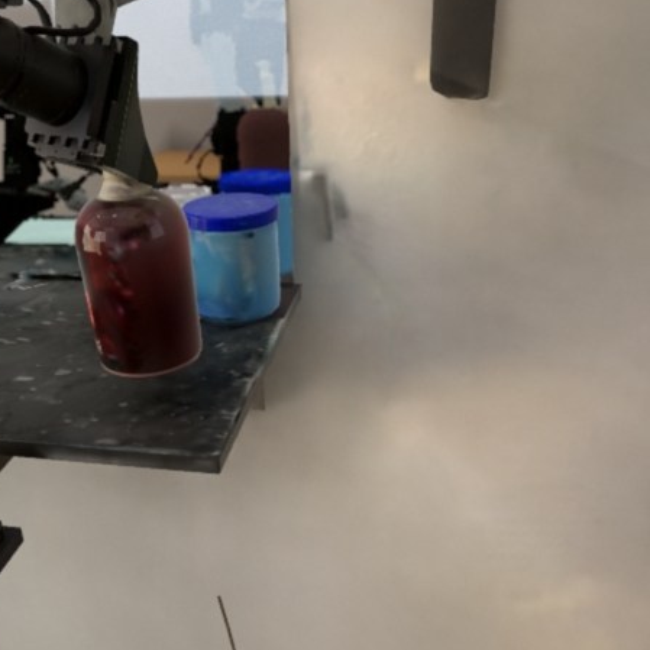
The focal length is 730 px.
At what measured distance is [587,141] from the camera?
2.794 ft

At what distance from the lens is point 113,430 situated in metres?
0.65

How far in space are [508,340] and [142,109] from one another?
0.55 meters

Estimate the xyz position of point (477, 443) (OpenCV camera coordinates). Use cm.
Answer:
(21.2, 16.6, 103.1)

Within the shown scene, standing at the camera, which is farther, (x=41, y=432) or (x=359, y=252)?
(x=359, y=252)

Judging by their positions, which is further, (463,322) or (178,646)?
(178,646)

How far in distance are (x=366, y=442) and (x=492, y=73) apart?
52.0cm

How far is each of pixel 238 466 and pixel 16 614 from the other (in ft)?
1.88

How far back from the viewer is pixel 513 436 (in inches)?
40.10

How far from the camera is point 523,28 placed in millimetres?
811

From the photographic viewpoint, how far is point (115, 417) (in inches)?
26.31

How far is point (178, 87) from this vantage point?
2.882 feet

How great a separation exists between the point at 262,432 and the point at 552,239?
1.585 feet

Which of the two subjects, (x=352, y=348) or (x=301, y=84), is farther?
(x=352, y=348)

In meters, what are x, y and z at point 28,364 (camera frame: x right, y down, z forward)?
(-0.322, 0.042, 0.769)

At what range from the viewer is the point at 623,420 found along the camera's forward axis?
98.7 cm

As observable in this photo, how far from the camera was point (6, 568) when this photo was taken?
126.0cm

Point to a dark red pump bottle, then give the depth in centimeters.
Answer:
(151, 283), 60.8 centimeters
